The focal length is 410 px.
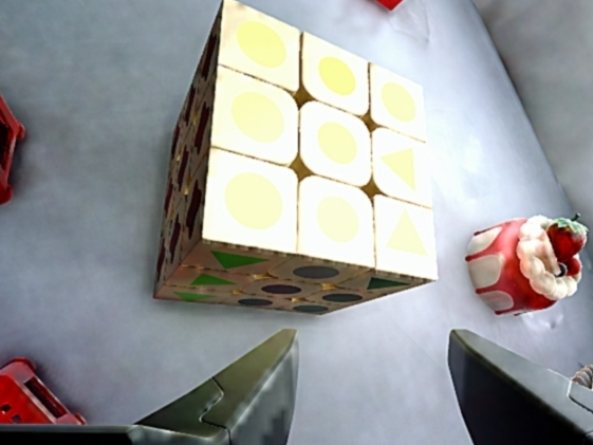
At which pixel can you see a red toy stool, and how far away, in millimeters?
[32,409], 123 millimeters

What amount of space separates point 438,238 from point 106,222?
0.21 m

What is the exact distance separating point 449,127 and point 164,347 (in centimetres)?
27.0

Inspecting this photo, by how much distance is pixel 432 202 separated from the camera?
0.29 metres

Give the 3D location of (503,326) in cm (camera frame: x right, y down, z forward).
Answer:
(15.0, 7.5, 28.2)

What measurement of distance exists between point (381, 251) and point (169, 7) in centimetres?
19.4

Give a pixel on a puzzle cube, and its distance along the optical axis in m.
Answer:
[285,198], 0.129 m

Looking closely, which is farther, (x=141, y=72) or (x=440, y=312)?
(x=440, y=312)

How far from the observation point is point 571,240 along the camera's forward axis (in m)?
0.24

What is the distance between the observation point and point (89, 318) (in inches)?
6.77

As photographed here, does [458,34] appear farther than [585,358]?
Yes

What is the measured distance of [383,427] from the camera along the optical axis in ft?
0.70

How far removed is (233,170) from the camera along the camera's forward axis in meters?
0.12

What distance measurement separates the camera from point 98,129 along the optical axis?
202 millimetres

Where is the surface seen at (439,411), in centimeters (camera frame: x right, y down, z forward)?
(8.6, 11.3, 23.3)

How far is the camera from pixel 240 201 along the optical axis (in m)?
0.12

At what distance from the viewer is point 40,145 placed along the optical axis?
0.19 metres

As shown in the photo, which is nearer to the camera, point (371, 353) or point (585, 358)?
point (371, 353)
